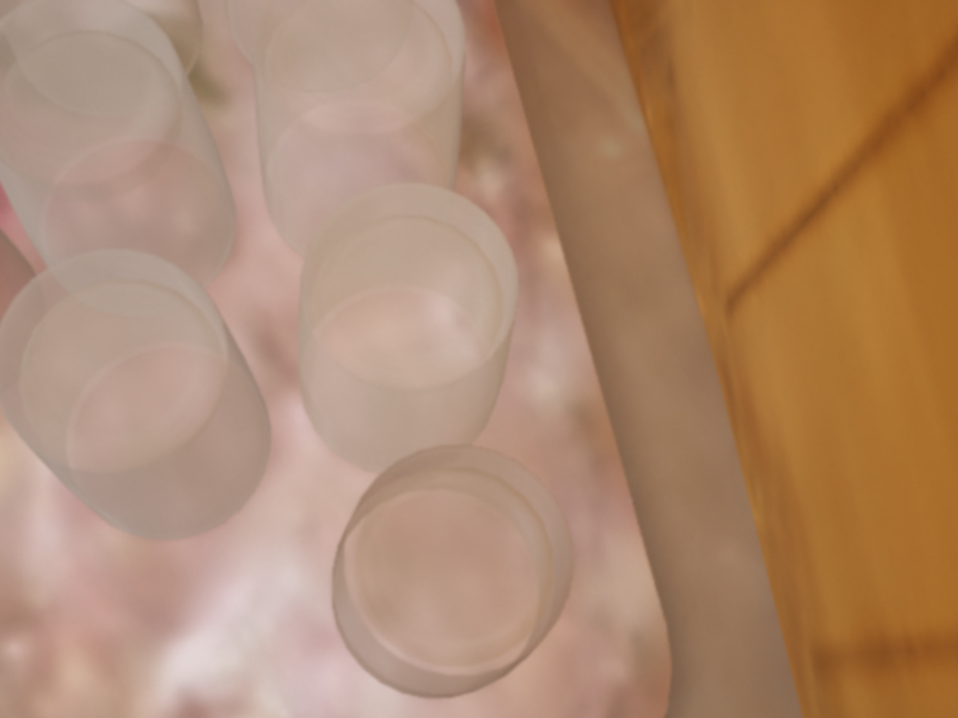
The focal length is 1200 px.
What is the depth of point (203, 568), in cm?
34.2
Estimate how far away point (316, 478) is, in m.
0.350
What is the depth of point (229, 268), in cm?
36.4
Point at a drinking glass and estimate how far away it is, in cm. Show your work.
Pixel: (444, 531)
Edge pixels: (349, 521), (553, 624)
Size in the image = √((553 - 349)² + (624 - 521)²) = 229 px
Actual size ≈ 4.9 cm
Distance = focal length · actual size / size in the image = 1200 · 4.9 / 229 = 25.7 cm
